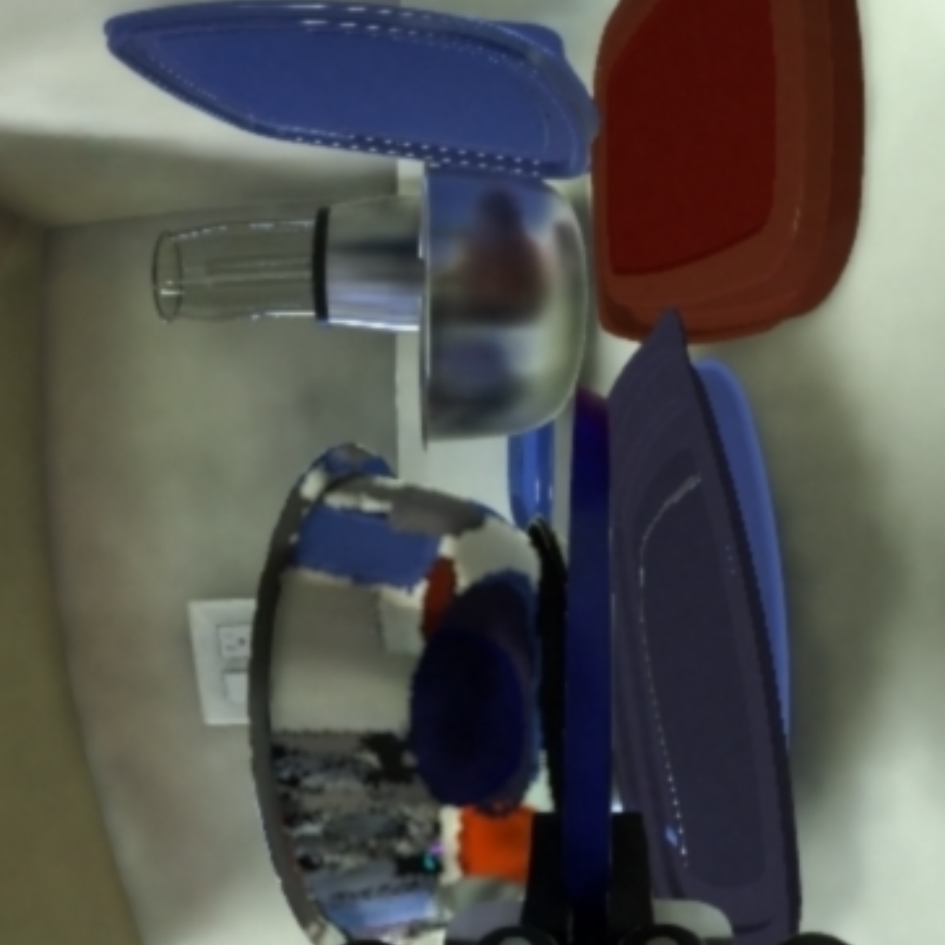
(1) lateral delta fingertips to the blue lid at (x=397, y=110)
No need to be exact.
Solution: 10 cm left.
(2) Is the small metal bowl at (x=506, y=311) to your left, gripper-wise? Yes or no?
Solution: Yes.
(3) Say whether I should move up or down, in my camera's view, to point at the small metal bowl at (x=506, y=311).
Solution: Up.
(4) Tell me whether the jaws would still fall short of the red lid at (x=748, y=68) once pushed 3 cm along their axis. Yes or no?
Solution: Yes.
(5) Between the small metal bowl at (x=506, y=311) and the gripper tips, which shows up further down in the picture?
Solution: The gripper tips.
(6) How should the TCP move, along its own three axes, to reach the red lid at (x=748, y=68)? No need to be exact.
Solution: 4 cm right / 18 cm up / 7 cm forward.
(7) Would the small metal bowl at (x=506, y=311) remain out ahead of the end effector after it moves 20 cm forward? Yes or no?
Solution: Yes.
